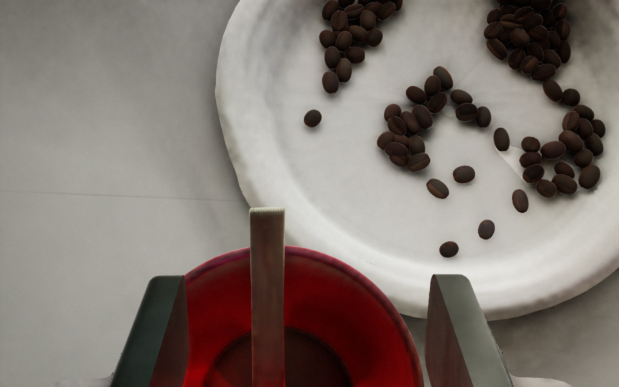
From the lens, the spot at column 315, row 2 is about 37 cm away.
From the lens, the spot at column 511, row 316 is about 31 cm away.
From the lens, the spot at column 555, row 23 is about 37 cm away.
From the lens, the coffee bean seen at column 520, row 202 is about 34 cm away.
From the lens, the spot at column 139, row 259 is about 33 cm away.
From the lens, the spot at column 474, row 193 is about 34 cm away.
